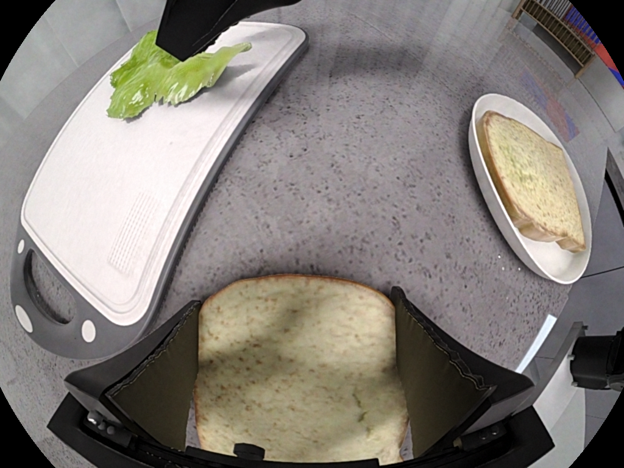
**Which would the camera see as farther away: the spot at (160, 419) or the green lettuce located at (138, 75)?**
The farther one is the green lettuce located at (138, 75).

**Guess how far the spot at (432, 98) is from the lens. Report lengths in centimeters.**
Somewhere near 16.7 cm.

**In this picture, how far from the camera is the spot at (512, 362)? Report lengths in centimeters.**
10.9 cm.

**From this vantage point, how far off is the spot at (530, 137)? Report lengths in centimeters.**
The camera is 13.9 cm from the spot at (530, 137).

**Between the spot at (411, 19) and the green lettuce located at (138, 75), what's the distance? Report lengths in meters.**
My estimate is 0.347 m.

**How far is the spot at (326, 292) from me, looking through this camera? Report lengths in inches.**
Close to 4.1 in.

